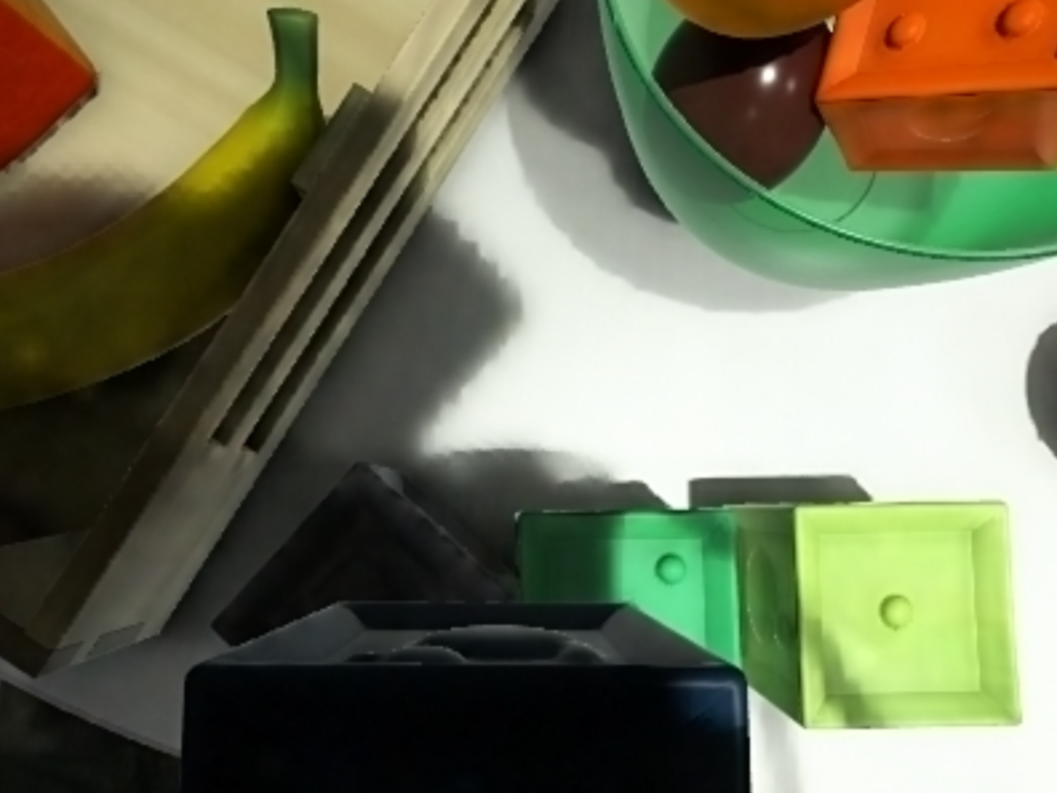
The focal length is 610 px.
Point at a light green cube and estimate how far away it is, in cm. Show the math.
Location: (935, 580)
Endpoints: (870, 502), (875, 728)
Size in pixels = sqrt((875 - 870)^2 + (728 - 502)^2) = 226 px
Real size ≈ 5.4 cm
Depth = focal length * real size / size in pixels = 610 * 5.4 / 226 = 14.6 cm
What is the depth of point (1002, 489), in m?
0.204
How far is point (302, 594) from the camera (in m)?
0.152
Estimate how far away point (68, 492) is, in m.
0.199
